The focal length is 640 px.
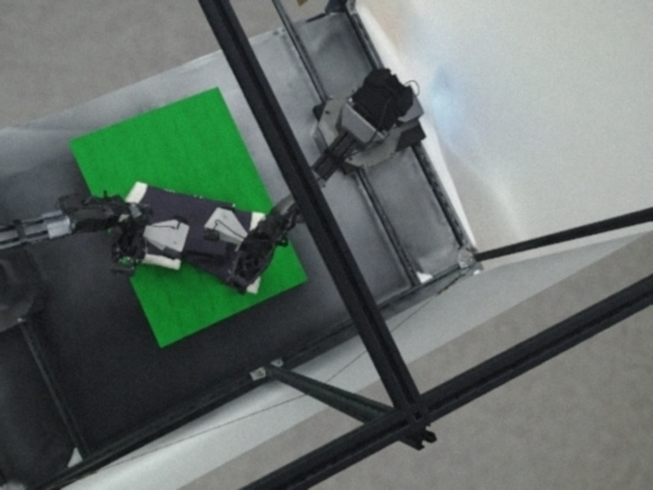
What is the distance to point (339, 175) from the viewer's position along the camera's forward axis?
1624mm

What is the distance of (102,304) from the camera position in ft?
4.803

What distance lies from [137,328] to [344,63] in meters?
0.841

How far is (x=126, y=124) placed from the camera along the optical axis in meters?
1.461

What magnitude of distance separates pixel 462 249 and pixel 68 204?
0.953m

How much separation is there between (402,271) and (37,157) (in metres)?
0.906

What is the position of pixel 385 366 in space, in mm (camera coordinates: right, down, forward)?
(47, 97, 514)

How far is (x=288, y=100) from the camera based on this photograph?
1625mm

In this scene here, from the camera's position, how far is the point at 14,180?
1.462 m

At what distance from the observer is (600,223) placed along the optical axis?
1.132m

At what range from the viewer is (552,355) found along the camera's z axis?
0.545 m

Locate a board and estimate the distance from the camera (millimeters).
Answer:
[110,157], 1443 millimeters

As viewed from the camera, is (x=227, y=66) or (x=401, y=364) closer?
(x=401, y=364)

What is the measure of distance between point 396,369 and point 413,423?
4.4 centimetres

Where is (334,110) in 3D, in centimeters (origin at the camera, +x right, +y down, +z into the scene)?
(2.1, -33.3, 159.8)

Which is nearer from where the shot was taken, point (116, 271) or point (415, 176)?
point (116, 271)

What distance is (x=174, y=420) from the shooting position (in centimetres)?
144.0

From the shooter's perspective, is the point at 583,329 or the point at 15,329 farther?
the point at 15,329
